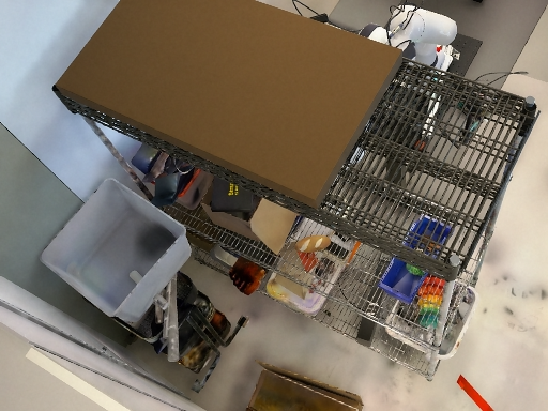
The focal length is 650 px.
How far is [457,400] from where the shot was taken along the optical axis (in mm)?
2998

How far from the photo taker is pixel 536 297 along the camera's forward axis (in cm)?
312.8

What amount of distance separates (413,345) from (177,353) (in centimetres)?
105.5

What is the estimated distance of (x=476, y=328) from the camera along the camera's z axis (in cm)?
311.7

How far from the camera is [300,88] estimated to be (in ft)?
6.045

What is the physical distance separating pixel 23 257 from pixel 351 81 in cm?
137.7

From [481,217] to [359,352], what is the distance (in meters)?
0.932

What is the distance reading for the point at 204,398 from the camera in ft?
10.513

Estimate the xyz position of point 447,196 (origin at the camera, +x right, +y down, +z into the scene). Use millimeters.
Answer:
(909, -48, 3419)

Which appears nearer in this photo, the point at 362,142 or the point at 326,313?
the point at 362,142

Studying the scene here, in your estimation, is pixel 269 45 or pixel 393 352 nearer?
pixel 269 45

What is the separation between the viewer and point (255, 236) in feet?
8.719

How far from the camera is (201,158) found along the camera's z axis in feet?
6.231

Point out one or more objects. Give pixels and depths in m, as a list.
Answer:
- translucent plastic tub (100,255): 2.680 m
- brown bread loaf (307,245): 2.613 m
- flat carton (328,84): 1.833 m
- blue plastic bin (395,279): 2.544 m

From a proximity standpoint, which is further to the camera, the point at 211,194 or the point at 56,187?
the point at 211,194

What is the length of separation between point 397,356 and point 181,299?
3.620ft

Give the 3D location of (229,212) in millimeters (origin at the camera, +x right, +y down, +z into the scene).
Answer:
(-179, 28, 2631)

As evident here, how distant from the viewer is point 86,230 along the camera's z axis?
2.609 meters
